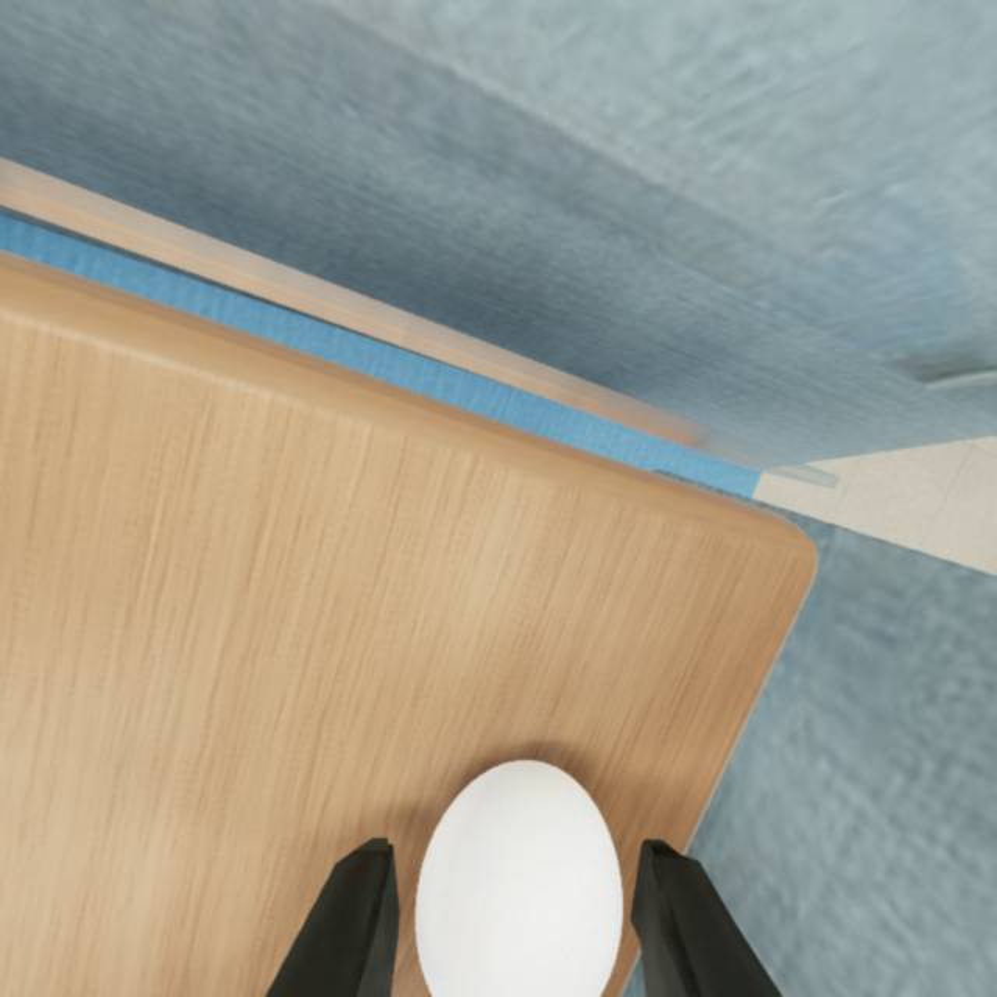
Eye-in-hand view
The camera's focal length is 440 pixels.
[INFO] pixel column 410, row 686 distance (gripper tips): 4.7 cm.
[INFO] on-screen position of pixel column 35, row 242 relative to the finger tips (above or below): Above.
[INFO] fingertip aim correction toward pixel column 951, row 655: Right: 10.1 cm; up: 4.6 cm.
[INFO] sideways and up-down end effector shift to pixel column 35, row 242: Left: 22.7 cm; up: 17.3 cm.
